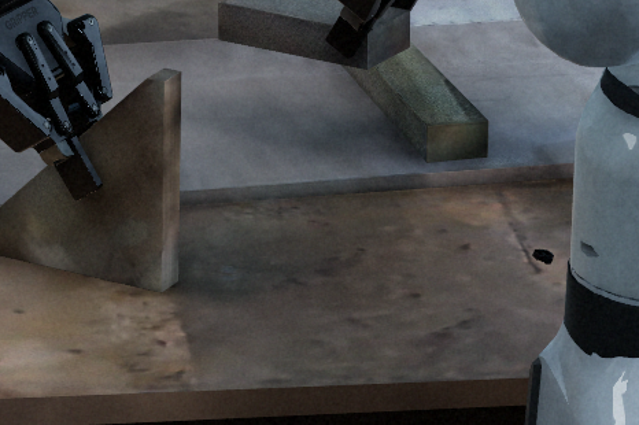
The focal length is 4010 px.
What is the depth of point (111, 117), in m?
2.469
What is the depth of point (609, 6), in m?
2.002
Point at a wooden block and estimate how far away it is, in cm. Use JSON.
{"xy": [429, 128], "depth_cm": 267.5}
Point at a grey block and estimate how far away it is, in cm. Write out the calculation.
Pixel: (279, 8)
Opposite edges: (218, 6), (409, 44)
Span in the image = √((409 − 218)² + (44 − 6)²) = 195 px
Actual span ≈ 13.0 cm
Distance = focal length × actual span ÷ span in the image = 4010 × 13.0 ÷ 195 = 267.3 cm
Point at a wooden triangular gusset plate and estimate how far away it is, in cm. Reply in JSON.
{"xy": [119, 220], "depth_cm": 248.9}
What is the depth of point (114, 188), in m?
2.483
